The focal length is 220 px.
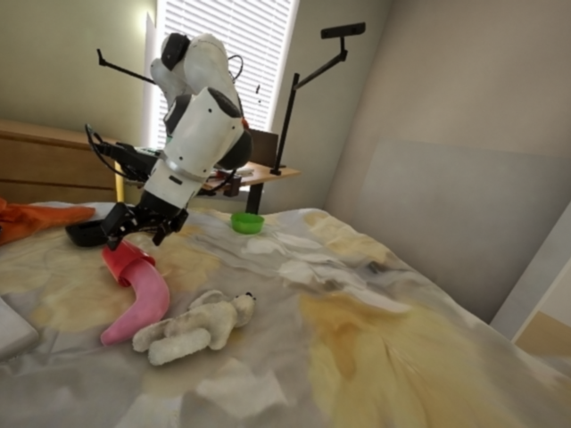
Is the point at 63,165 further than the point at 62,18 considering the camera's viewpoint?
No

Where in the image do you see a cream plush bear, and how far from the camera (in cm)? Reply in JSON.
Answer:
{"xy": [184, 329], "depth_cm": 32.9}

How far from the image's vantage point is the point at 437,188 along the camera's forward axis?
175.2 cm

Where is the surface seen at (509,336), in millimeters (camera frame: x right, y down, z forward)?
(1287, 710, 1367)

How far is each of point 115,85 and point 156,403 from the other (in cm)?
200.5

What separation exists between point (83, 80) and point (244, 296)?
6.456 feet

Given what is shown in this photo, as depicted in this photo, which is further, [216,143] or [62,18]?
[62,18]

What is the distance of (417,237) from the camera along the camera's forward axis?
1.86 meters

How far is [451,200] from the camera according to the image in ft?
5.49

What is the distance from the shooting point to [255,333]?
16.15 inches

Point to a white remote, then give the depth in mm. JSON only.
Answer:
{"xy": [7, 330], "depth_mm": 296}

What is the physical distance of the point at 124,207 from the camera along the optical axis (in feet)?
1.20

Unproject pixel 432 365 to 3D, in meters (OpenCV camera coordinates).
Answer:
(0.278, 0.290, 0.445)

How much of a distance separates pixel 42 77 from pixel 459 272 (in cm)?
305.1

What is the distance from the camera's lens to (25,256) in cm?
43.6

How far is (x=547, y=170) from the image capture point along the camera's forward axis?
1.30 m

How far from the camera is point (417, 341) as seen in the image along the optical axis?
0.49m

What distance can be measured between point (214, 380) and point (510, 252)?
1.79 m

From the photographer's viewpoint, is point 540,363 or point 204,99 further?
point 540,363
